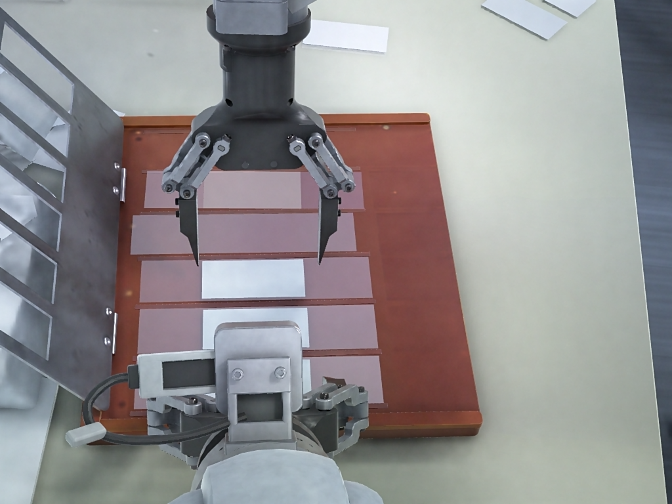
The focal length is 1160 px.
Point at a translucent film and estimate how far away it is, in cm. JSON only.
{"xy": [154, 280], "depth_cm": 86.1}
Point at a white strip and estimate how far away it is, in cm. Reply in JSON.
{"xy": [213, 285], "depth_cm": 85.9}
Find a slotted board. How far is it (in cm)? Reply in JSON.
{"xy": [89, 273], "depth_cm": 82.4}
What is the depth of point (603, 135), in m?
1.007
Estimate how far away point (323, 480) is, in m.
0.478
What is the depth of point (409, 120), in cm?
98.3
